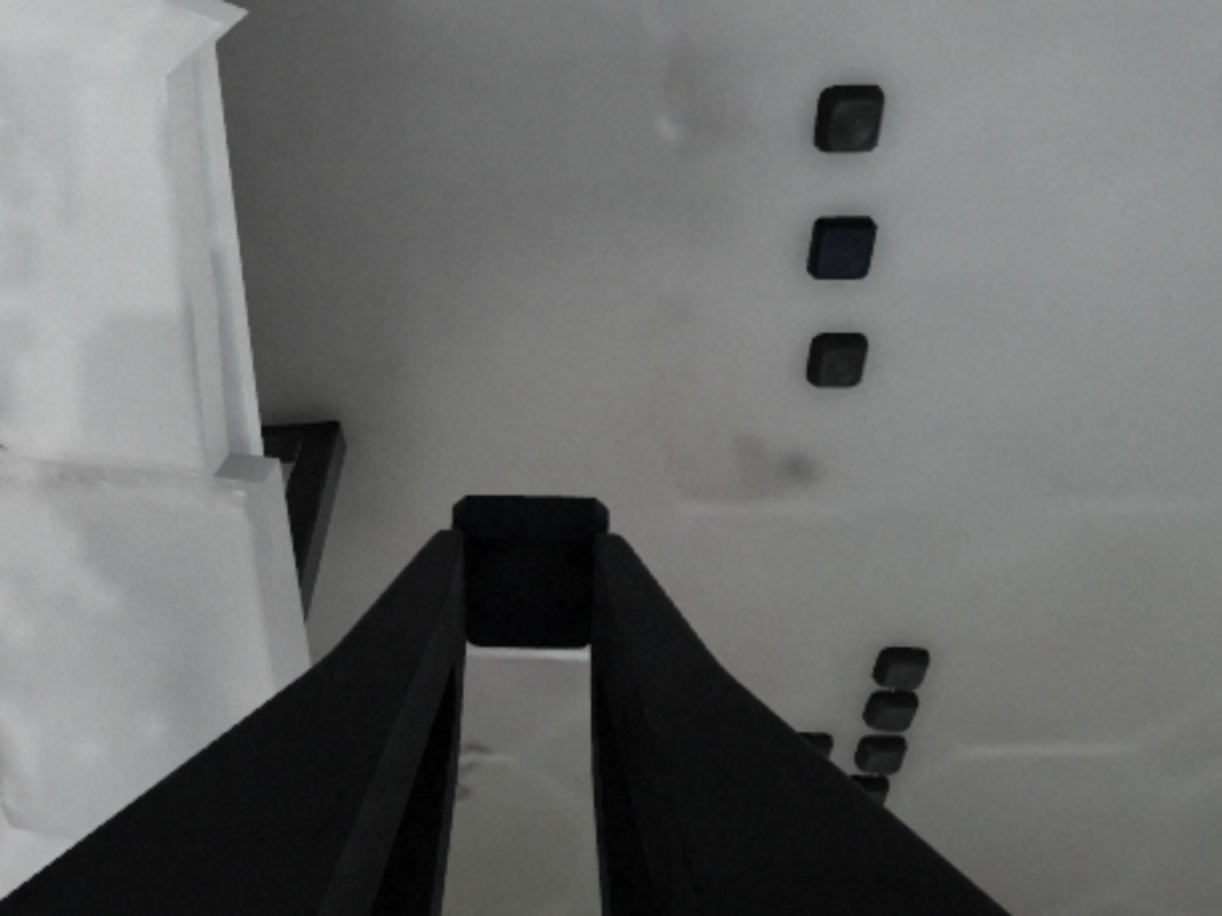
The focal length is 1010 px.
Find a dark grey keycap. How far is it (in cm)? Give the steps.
Pixel: (837, 107)
Edge pixels: (814, 119), (883, 119)
Span in the image = 883 − 814 = 69 px
Actual span ≈ 1.8 cm
Depth = focal length × actual span / span in the image = 1010 × 1.8 / 69 = 26.3 cm
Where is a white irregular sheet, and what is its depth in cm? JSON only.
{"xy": [6, 246], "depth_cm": 13.5}
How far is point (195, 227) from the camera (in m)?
0.132
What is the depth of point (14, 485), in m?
0.157
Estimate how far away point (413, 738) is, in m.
0.078
